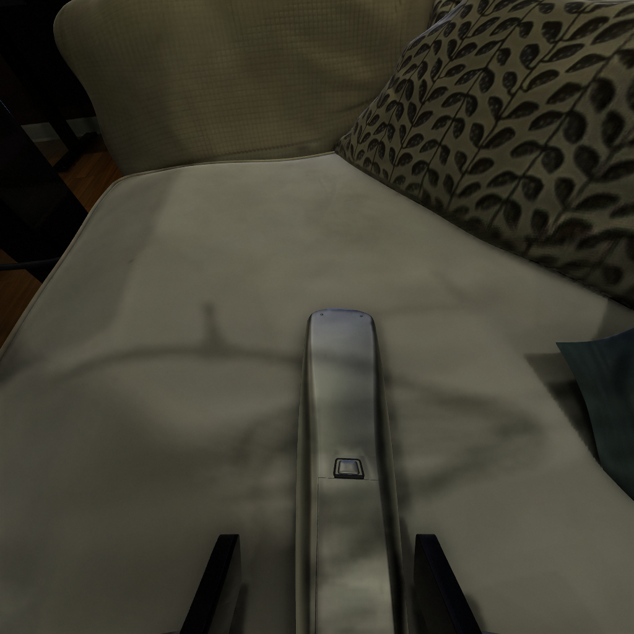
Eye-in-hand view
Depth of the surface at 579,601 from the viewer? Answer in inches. Around 4.0 in.
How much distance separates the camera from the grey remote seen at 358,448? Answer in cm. Around 11.8 cm.
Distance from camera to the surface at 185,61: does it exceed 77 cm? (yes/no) No.
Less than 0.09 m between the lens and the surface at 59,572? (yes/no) No.
